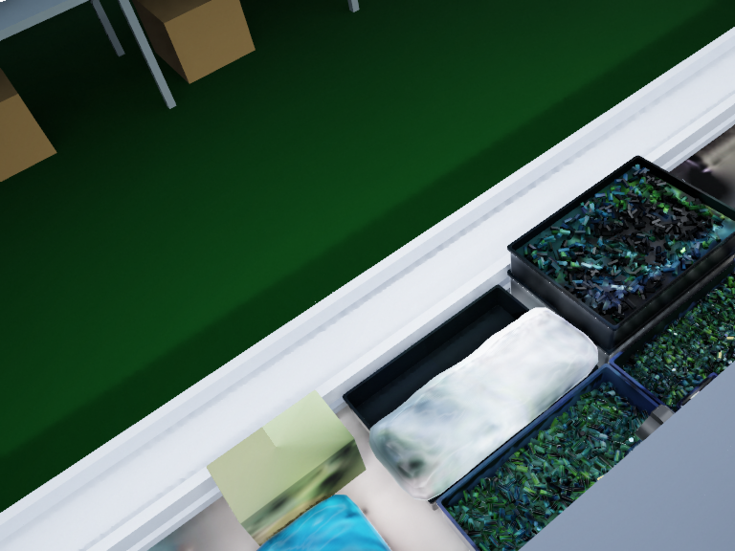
Please report the distance between the lens and the dark capacitor bin at pixel [699, 294].
approximately 1.29 metres
Depth of the white package at pixel [449, 420] from the viewer?
approximately 1.13 metres
Please report the distance between the lens and the surface at [266, 293].
approximately 2.44 metres
Please tell me the depth of the surface at [316, 249] as seen from the camera.
approximately 2.54 metres
How far do you reckon the dark capacitor bin at pixel [699, 294] is from the white package at pixel [449, 420]?
approximately 0.56 metres
If you measured from the camera, how much farther would the surface at [171, 382] be than the surface at [439, 491]?
approximately 1.16 metres
Camera-to-surface at [148, 547] range?
approximately 1.20 metres
